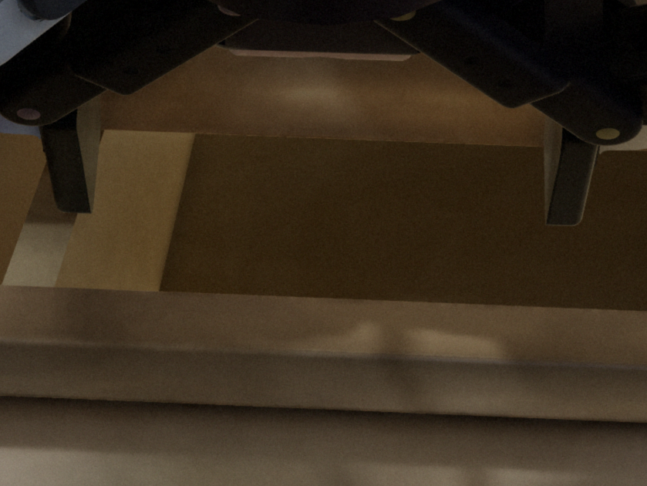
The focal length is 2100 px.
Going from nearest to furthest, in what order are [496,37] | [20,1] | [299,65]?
[20,1] → [496,37] → [299,65]

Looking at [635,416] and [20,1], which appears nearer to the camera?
[20,1]

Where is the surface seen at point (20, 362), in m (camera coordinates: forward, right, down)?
(0.373, -0.054, 0.021)

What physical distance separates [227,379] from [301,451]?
24 millimetres

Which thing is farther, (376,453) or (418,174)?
(418,174)

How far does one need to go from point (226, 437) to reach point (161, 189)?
25.0 centimetres

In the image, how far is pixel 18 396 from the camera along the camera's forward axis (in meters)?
0.390

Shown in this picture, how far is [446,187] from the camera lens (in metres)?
0.698

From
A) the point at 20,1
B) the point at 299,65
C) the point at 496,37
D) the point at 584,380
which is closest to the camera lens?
the point at 20,1

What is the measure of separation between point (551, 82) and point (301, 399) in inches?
3.03

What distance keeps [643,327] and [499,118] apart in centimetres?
7.0

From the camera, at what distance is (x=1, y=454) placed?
38.8 cm

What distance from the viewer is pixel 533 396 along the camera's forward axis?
37.1 centimetres

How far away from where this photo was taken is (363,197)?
2.266ft

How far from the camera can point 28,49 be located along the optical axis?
35.8 centimetres

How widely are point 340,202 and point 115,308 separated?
0.311 meters

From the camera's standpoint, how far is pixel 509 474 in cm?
38.5

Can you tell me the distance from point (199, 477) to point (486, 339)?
0.060 meters

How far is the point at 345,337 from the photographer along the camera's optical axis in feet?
1.225

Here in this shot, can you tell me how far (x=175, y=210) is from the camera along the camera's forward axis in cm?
67.3

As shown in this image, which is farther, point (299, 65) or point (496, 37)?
point (299, 65)

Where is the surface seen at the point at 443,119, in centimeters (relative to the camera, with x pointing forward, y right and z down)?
(43.2, 2.5, -2.5)

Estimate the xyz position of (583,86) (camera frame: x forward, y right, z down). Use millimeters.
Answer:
(345, 43, -26)
